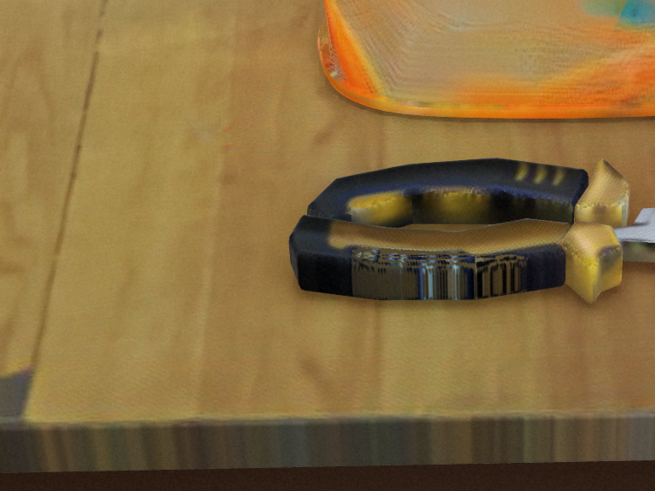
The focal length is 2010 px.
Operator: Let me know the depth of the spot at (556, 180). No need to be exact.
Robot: 63 centimetres
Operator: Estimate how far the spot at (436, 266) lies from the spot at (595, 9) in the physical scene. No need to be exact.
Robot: 12 centimetres
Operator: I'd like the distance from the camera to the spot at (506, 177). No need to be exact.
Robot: 63 centimetres
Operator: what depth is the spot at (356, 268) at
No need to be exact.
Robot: 60 centimetres
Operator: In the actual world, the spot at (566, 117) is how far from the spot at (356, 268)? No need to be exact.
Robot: 12 centimetres
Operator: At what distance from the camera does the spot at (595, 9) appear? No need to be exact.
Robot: 67 centimetres
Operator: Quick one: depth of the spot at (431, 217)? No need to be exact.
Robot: 64 centimetres
